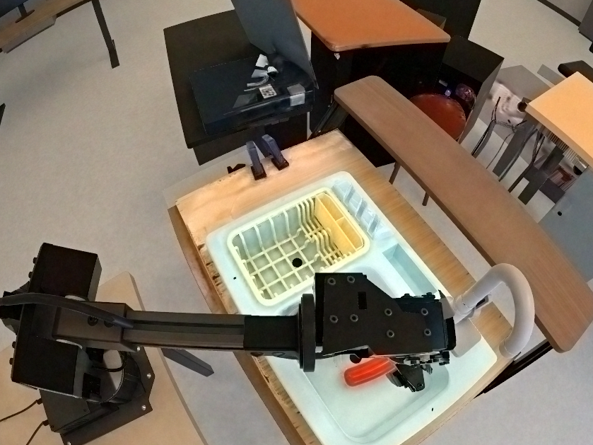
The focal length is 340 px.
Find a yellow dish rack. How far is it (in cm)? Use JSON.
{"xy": [330, 219], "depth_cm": 50.9}
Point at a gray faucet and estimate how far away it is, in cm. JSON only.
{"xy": [524, 295], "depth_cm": 27.2}
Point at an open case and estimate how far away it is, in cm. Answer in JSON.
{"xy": [261, 9], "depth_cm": 78.1}
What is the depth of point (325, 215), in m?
0.52
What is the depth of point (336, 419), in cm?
43.0
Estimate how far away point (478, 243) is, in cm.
49.9
